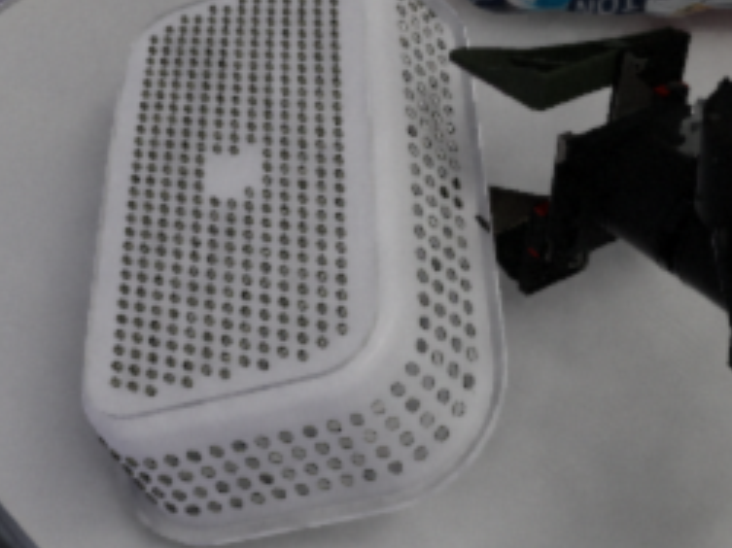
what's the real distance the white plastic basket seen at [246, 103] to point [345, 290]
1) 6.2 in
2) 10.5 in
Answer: 1) 6.2 in
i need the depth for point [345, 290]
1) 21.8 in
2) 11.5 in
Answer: 1) 21.8 in
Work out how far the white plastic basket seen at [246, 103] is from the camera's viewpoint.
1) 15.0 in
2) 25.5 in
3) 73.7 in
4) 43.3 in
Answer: 2) 25.5 in
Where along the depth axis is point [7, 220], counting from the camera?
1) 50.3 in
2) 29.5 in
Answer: 2) 29.5 in
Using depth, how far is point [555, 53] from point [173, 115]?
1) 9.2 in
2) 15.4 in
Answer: 1) 9.2 in
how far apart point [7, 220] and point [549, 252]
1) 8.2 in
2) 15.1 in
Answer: 2) 15.1 in
